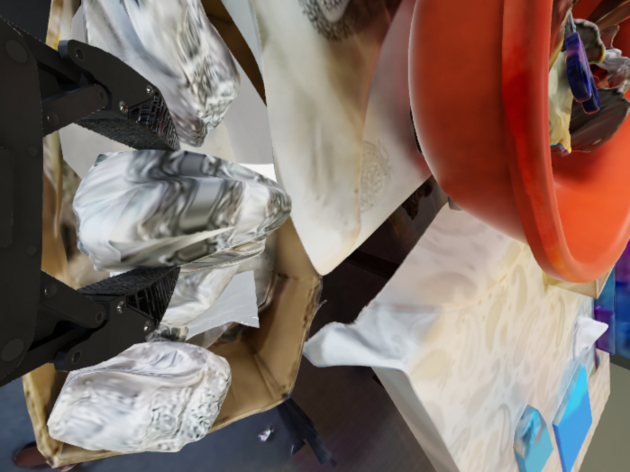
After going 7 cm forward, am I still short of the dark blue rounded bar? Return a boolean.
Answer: False
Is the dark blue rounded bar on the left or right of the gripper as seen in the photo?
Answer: right
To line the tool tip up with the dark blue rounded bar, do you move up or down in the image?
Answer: Up in the wrist-cam view.
